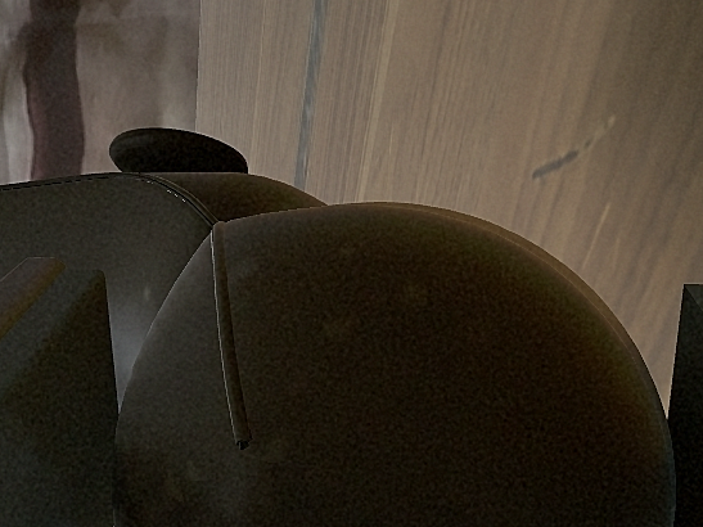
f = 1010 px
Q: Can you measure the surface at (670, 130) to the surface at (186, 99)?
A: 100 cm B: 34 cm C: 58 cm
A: C: 58 cm
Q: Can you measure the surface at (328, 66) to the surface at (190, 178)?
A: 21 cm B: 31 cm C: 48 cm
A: B: 31 cm
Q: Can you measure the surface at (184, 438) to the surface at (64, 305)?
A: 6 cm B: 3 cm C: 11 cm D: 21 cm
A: B: 3 cm
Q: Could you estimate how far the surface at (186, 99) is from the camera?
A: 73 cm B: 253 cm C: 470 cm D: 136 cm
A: A: 73 cm
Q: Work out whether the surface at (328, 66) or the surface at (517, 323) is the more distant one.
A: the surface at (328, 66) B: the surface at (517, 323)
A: A: the surface at (328, 66)
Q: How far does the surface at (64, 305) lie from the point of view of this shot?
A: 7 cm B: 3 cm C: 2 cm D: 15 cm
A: A: 7 cm
